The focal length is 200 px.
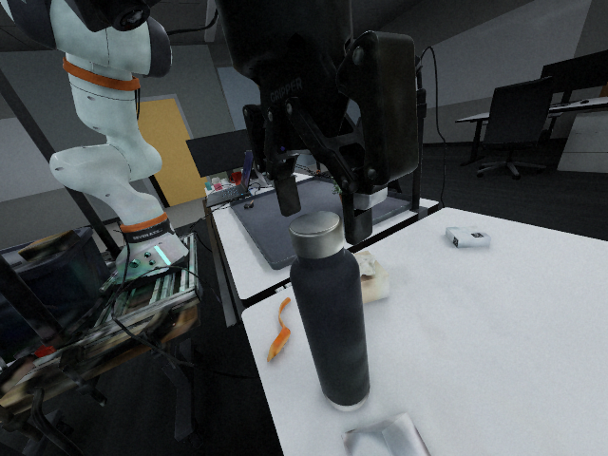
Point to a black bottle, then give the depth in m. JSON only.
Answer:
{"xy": [320, 310], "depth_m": 0.183}

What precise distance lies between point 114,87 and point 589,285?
102.4cm

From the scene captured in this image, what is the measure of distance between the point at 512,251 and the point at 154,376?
1.63 meters

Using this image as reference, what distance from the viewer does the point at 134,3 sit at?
0.10 meters

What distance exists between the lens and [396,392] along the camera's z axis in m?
0.28

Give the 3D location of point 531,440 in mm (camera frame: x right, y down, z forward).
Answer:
(248, 231, 217)

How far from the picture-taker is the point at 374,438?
218 millimetres

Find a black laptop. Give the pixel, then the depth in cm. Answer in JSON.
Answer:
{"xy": [239, 192], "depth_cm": 140.0}

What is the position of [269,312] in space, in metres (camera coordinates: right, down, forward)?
(-0.077, 0.187, 0.444)

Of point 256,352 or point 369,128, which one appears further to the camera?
point 256,352

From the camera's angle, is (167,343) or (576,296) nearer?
(576,296)

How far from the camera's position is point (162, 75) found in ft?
1.44

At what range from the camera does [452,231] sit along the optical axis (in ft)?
1.76

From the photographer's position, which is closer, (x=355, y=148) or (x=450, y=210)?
(x=355, y=148)

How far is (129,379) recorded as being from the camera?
1.10 metres

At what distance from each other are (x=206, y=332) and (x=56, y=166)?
3.799 ft

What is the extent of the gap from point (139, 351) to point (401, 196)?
96.5 cm

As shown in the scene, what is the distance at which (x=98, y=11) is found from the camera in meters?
0.10

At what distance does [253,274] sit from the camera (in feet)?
1.86
